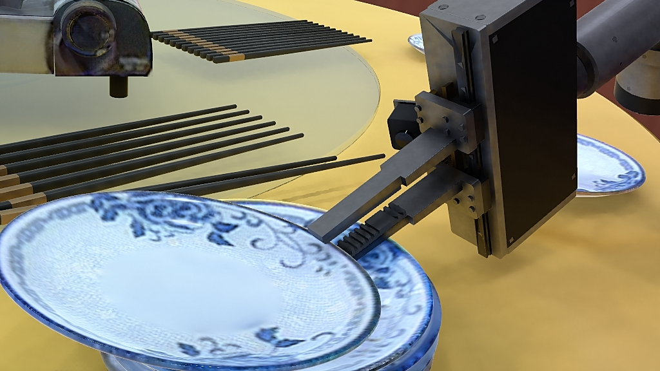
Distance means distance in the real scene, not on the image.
[request] How far is the spot at x=516, y=195 from the spot at x=490, y=4? Use a full sentence.
[reply] Measured point to point, the spot at x=516, y=195 and the spot at x=490, y=4 are 5 inches apart.
[request] How far is the spot at x=148, y=174 from the spot at x=441, y=31? Use a full sentence.
[reply] Measured point to point, the spot at x=148, y=174 and the spot at x=441, y=31 are 9 inches apart.
[request] How far is the spot at x=349, y=245 from the spot at x=236, y=272? Use a full sentence.
[reply] Measured point to point, the spot at x=349, y=245 and the spot at x=236, y=272 are 3 inches apart.
[request] whats closer to the camera the spot at x=148, y=174 or the spot at x=349, y=245
Use a full sentence.
[reply] Comparing how far the spot at x=148, y=174 and the spot at x=349, y=245 are from the camera, the nearer is the spot at x=349, y=245.
[request] What distance is the spot at x=490, y=4 from the camera at? Use a full sentence.
[reply] From the lens, the spot at x=490, y=4 is about 15 inches away.
